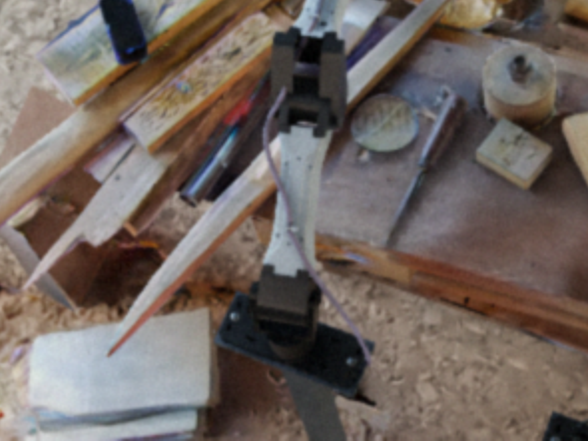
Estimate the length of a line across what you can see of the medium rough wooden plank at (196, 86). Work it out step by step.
True size ≈ 31.1 cm
Edge pixels: (134, 139), (288, 10)
Size in the image = √((288 − 134)² + (139 − 10)²) = 201 px
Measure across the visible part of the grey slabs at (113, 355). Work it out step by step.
True size ≈ 18.6 cm
Edge pixels: (109, 321), (122, 414)
Size in the image = √((122 − 109)² + (414 − 321)²) = 94 px
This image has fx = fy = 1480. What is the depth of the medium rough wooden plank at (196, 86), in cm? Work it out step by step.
Depth = focal length × true size / size in the image = 1480 × 31.1 / 201 = 229.0 cm
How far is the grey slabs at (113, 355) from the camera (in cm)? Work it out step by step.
Depth = focal length × true size / size in the image = 1480 × 18.6 / 94 = 292.9 cm
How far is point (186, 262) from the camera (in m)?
2.094
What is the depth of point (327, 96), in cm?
189.0
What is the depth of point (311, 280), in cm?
192.5
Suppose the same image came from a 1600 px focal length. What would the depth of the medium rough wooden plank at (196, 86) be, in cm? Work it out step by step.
Depth = focal length × true size / size in the image = 1600 × 31.1 / 201 = 247.6 cm
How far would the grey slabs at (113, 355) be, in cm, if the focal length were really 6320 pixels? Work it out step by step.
Depth = focal length × true size / size in the image = 6320 × 18.6 / 94 = 1250.6 cm
